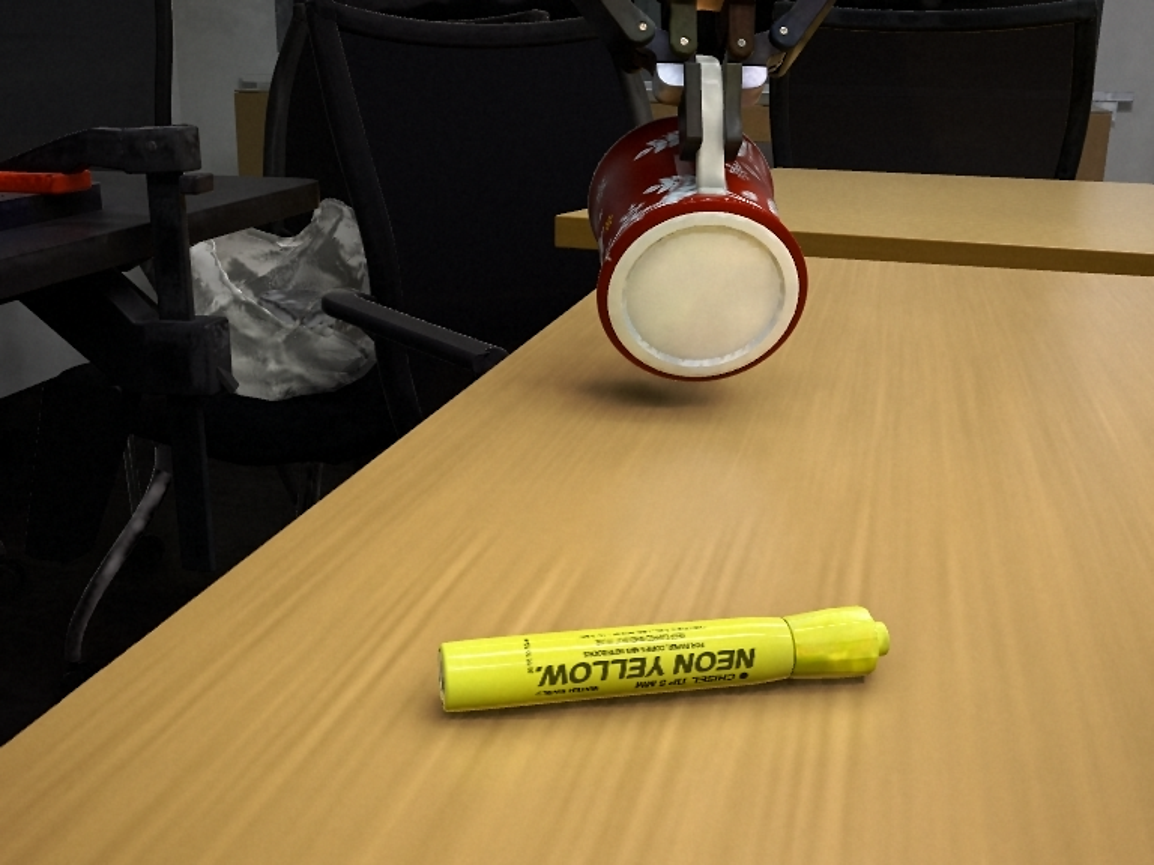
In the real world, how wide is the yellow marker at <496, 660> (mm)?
17 mm

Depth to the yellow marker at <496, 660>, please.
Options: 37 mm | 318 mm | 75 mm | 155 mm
318 mm

